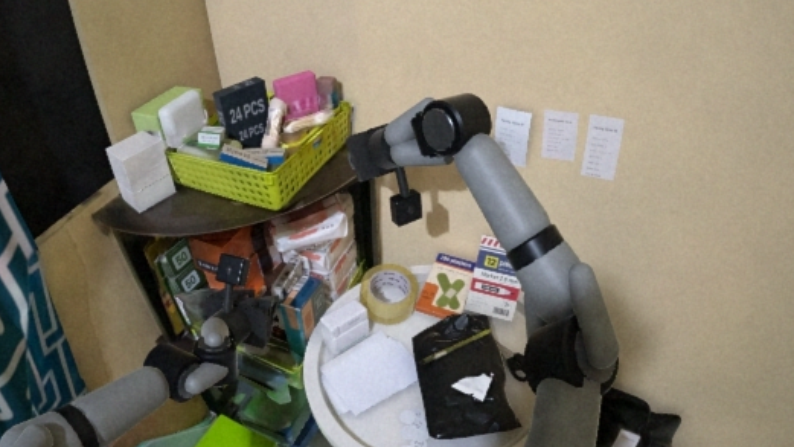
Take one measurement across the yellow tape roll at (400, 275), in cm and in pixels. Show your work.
Real size ≈ 10.6 cm
Edge pixels: (360, 294), (417, 294)
Size in the image = 417 - 360 = 57 px
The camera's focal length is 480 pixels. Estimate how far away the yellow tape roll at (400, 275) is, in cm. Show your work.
Distance from the camera = focal length × real size / size in the image = 480 × 10.6 / 57 = 89.3 cm
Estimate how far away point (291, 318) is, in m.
0.810
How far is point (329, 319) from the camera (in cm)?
79.8
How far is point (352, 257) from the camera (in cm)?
96.0
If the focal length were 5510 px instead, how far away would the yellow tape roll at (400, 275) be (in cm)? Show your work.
Distance from the camera = focal length × real size / size in the image = 5510 × 10.6 / 57 = 1024.7 cm
